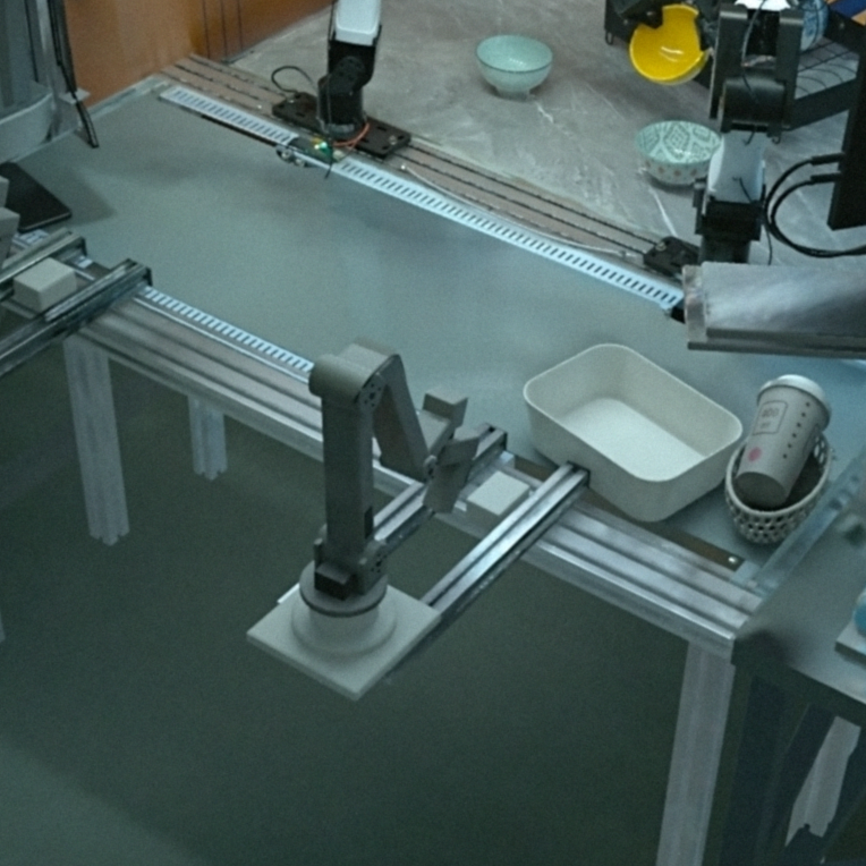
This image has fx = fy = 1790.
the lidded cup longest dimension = 0.14 meters
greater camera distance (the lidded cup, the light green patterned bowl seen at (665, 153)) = the light green patterned bowl
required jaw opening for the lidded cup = 0.06 meters
